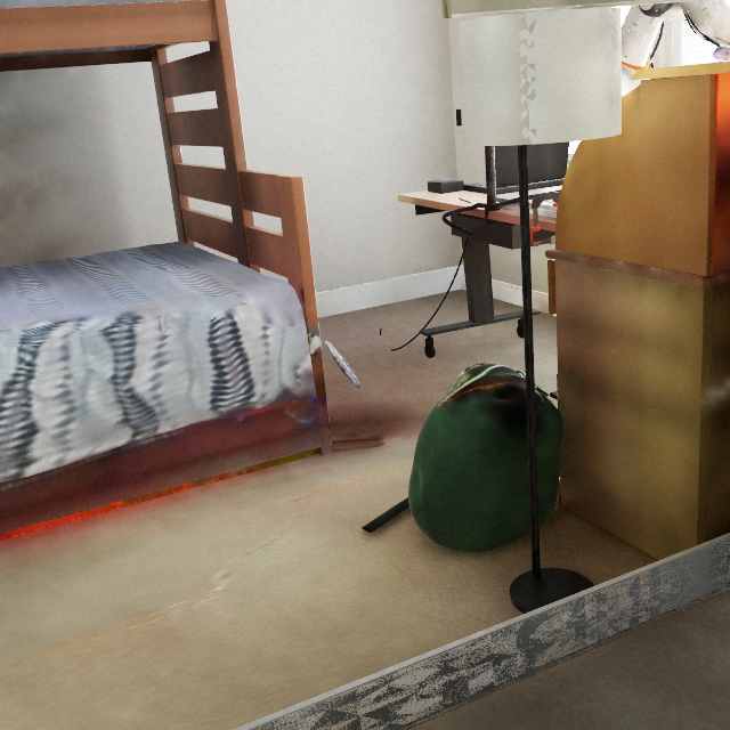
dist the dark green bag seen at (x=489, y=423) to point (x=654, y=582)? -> 0.54 m
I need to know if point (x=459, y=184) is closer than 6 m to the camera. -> yes
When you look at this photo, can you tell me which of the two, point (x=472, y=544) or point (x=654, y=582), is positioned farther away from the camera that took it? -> point (x=472, y=544)
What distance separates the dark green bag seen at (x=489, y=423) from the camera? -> 2.17 m
